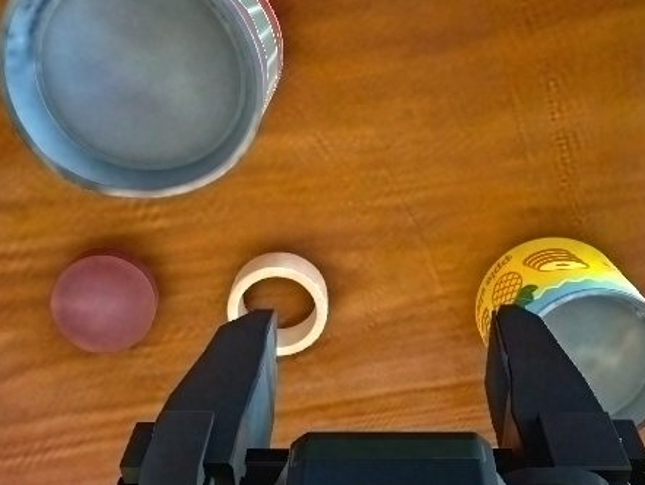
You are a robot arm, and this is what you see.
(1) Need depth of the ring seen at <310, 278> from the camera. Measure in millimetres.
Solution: 263
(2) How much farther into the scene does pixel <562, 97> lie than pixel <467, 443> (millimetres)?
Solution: 159
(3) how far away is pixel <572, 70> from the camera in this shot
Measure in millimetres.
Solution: 244
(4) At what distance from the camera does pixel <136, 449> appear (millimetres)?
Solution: 126
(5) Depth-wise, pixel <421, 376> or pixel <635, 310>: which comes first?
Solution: pixel <635, 310>
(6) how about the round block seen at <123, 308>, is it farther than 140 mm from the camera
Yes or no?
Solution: Yes.
